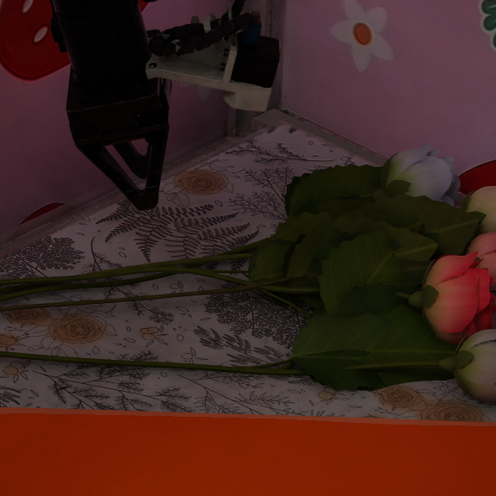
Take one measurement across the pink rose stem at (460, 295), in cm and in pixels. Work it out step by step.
Physical size ≈ 5.9 cm
Opposite edges: (426, 326), (488, 271)
Size in the image = √((488 - 426)² + (326 - 271)²) = 83 px
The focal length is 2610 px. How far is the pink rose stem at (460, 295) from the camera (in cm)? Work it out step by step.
Distance from the camera = focal length × physical size / size in the image = 2610 × 5.9 / 83 = 185.5 cm
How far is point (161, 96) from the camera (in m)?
1.80
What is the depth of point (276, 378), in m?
1.83
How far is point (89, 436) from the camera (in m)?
1.76
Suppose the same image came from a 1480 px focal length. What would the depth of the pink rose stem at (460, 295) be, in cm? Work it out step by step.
Distance from the camera = focal length × physical size / size in the image = 1480 × 5.9 / 83 = 105.2 cm
